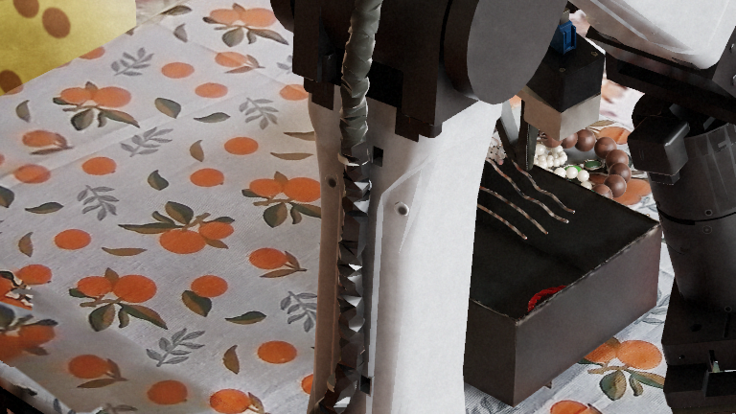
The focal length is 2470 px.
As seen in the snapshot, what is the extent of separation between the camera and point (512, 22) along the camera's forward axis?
0.897 metres

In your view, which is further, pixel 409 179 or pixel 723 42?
pixel 723 42

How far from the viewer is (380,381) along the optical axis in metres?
0.975

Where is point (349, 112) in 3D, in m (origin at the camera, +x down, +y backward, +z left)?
(-0.034, -0.900, 0.007)

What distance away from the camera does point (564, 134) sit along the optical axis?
50.02 inches

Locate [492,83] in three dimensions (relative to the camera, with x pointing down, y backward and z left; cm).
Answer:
(-4.5, -90.0, -4.5)

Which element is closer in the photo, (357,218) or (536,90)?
(357,218)

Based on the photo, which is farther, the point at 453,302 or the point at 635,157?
the point at 635,157

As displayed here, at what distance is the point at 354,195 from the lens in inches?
36.65

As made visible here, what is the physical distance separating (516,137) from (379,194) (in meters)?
0.456

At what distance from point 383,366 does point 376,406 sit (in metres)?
0.020

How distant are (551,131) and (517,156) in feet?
0.366

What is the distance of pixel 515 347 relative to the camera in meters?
1.324

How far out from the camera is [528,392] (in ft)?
4.435

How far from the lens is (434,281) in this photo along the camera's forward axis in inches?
37.88

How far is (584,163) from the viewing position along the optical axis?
5.087 ft

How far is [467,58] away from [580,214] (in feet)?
1.864
